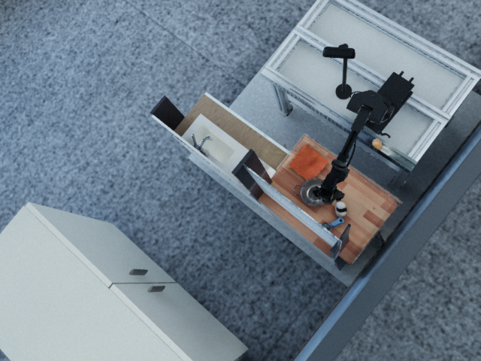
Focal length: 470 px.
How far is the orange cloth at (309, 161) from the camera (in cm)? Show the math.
Actual span: about 10.0 cm
Endpoints: (299, 174), (317, 152)
Apparent span = sqrt((317 - 299)^2 + (174 - 152)^2) = 28 px
Distance from the camera = focal length * actual span / apparent span = 470 * 10.0 / 28 = 167.9 cm
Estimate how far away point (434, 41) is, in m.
2.267
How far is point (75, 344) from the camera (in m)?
1.553
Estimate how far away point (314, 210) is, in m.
1.650
